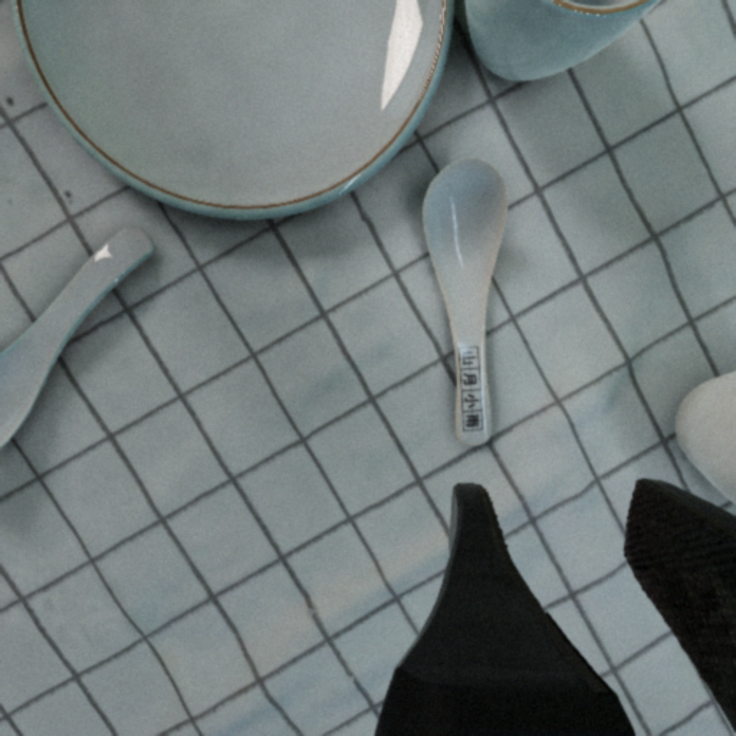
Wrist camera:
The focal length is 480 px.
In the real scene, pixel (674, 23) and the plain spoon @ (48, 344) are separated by 32.2cm, point to point.
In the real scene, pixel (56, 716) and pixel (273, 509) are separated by 15.0cm, point to point.
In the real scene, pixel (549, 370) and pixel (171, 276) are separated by 18.6cm, point to point.
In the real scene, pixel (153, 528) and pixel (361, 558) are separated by 10.3cm, point to point.
